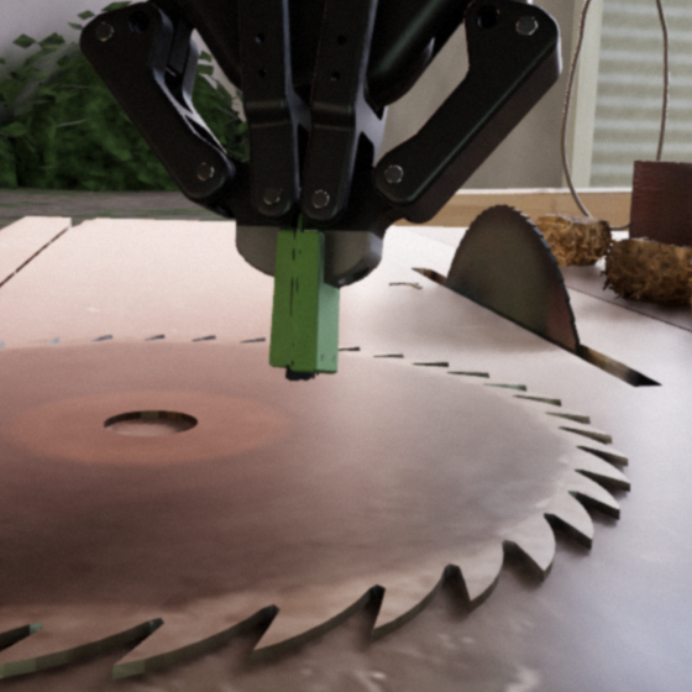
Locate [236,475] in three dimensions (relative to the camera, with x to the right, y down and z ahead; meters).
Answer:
(-0.028, 0.033, 0.244)

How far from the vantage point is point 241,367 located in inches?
14.35

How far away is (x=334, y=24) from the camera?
0.238 metres

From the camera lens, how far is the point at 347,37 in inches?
9.35

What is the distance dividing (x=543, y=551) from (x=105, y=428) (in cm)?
13.9

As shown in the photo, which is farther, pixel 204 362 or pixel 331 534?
pixel 204 362

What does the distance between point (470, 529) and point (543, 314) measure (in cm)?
28.3

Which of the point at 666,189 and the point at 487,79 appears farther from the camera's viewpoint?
the point at 666,189

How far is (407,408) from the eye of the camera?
314 millimetres

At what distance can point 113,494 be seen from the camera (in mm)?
228

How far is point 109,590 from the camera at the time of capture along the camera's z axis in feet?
0.589

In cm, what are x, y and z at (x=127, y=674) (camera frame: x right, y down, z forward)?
(-3.5, 5.3, 15.5)

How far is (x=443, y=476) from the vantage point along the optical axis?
0.248 metres

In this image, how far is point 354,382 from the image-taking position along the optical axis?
1.138ft

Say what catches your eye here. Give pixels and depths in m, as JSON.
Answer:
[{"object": "circular saw blade", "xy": [271, 535], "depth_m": 0.207}]

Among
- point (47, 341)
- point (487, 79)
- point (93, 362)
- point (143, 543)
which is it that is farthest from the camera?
point (47, 341)

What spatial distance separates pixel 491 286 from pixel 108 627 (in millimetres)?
422

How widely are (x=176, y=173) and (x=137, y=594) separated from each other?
0.381ft
